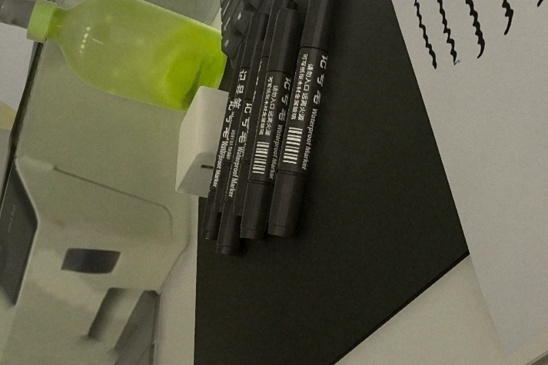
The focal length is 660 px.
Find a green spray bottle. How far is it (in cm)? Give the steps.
Location: (122, 48)
Opposite edges: (50, 21), (221, 78)
Size in the image = sqrt((221 - 50)^2 + (78 - 21)^2) = 180 px
Actual size: about 14.4 cm
Depth = focal length * actual size / size in the image = 660 * 14.4 / 180 = 52.8 cm
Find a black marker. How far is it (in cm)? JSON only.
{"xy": [319, 13], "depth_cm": 34.2}
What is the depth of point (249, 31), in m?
0.448
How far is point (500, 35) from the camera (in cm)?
21.5
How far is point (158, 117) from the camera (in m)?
0.597
